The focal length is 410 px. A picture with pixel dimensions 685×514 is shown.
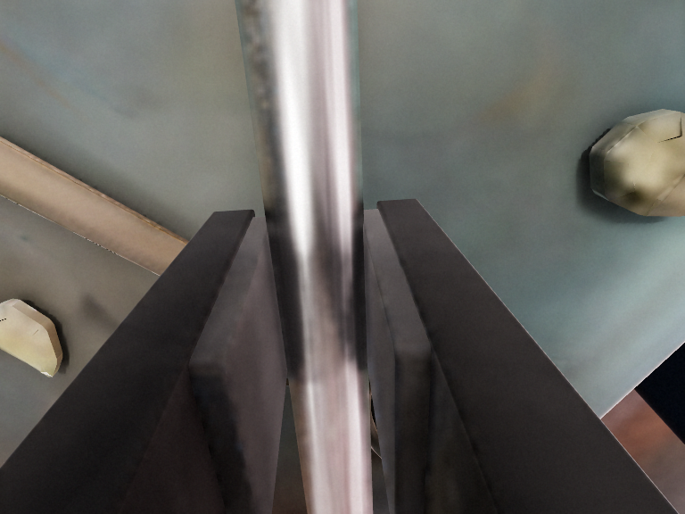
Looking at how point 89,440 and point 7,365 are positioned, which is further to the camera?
point 7,365

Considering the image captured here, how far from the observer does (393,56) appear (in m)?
0.10

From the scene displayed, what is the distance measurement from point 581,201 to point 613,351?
60 millimetres

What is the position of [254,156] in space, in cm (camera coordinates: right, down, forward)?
(-2.3, -2.6, 10.7)

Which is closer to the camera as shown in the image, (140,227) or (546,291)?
(140,227)

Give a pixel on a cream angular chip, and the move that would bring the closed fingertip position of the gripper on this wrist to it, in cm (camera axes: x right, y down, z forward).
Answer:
(16,323), offset (-9.0, 1.4, 4.6)

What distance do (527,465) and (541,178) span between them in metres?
0.10

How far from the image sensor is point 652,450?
3.320ft

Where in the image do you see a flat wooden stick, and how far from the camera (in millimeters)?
[121,225], 105 millimeters

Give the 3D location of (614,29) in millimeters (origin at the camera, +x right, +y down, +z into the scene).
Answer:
(64, -54, 97)

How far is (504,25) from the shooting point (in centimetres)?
9.6

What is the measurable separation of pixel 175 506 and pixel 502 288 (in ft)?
0.38

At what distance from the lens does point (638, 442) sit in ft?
3.27

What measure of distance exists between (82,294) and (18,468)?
0.12 metres

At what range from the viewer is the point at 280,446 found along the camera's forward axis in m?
0.16

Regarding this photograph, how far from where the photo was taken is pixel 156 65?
9.7cm

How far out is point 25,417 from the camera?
0.474 feet

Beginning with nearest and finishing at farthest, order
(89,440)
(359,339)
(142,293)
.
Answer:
(89,440), (359,339), (142,293)

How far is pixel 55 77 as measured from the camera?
0.318 ft
